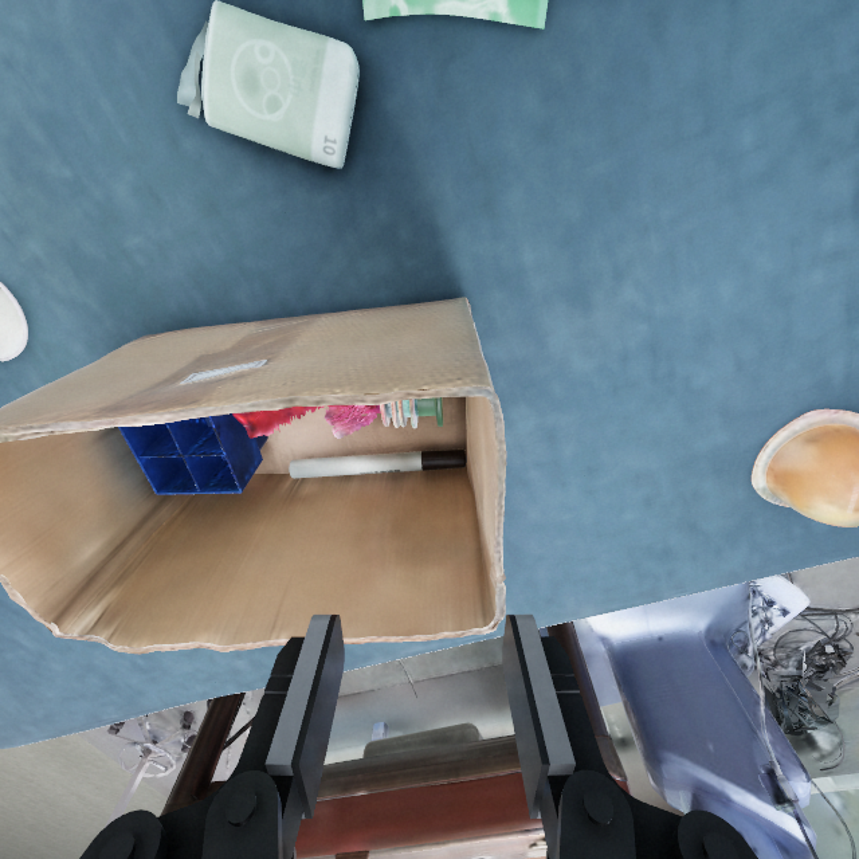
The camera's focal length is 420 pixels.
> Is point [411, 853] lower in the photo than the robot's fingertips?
Yes
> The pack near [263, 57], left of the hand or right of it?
Left
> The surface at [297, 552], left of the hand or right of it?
Left
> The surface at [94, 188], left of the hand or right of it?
Left
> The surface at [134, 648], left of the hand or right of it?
Left
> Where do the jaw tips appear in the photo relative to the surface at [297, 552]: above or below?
Below
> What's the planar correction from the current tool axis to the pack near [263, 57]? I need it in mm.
Left 83 mm and up 179 mm
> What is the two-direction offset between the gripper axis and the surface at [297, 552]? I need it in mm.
Left 83 mm and down 85 mm
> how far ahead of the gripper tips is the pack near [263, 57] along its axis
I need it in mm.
200 mm
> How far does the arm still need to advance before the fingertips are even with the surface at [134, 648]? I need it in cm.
7.1 cm
